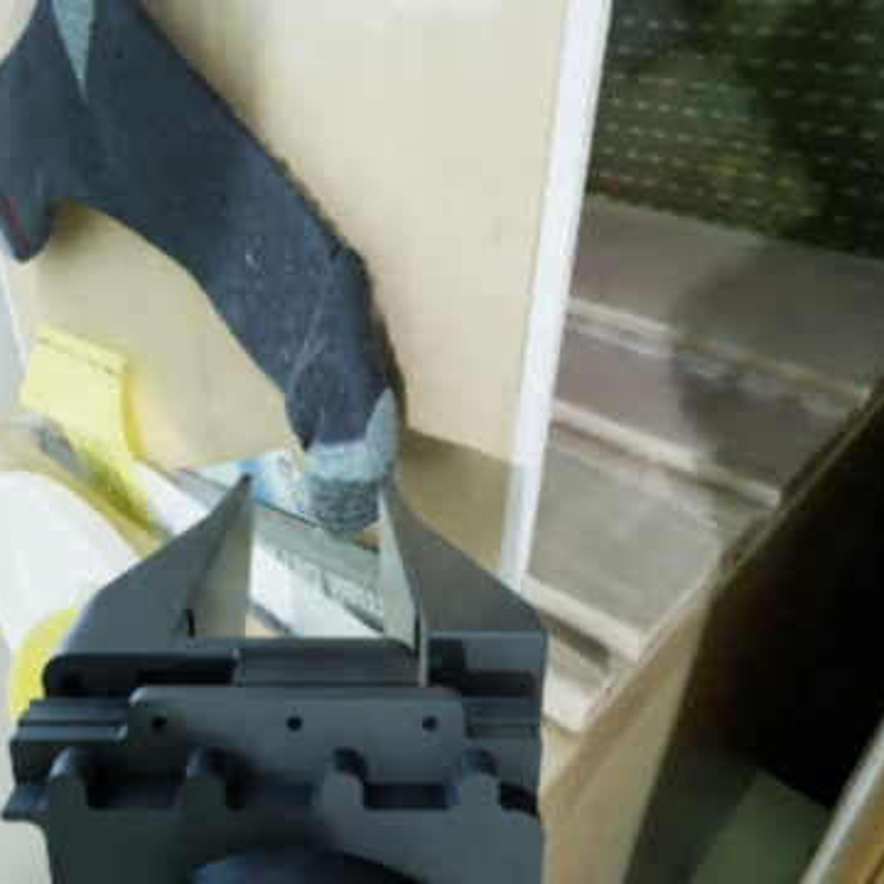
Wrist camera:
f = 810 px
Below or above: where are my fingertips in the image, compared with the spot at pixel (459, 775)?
In the image, the fingertips are above the spot at pixel (459, 775).
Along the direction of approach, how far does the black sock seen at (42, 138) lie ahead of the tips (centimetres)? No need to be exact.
13cm from the fingertips.
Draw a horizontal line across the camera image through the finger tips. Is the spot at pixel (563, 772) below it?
Yes.
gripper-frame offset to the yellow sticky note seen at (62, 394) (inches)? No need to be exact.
The TCP reaches the yellow sticky note seen at (62, 394) after a tool-frame translation of 5in to the left, 1in down and 8in forward.
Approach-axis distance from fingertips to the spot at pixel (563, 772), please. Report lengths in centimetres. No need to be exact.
Estimated 4cm.
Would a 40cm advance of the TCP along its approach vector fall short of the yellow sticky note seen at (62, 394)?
no
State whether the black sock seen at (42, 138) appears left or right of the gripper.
It's left for the black sock seen at (42, 138).
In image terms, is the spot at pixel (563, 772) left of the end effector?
no
